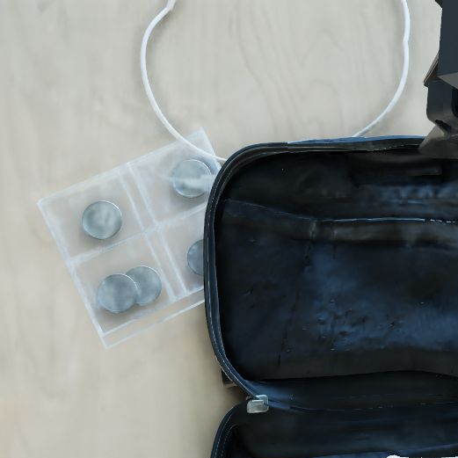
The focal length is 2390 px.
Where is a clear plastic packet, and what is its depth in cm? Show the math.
Position in the image: (119, 244)
Opposite edges: (119, 165), (187, 310)
Size in the image = √((187 − 119)² + (310 − 165)²) = 160 px
Real size ≈ 9.9 cm
Depth = focal length × real size ÷ size in the image = 2390 × 9.9 ÷ 160 = 147.9 cm
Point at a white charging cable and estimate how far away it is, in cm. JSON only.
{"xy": [149, 90], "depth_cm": 144.1}
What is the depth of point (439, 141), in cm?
133.6
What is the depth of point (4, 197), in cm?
143.4
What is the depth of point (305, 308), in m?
1.388
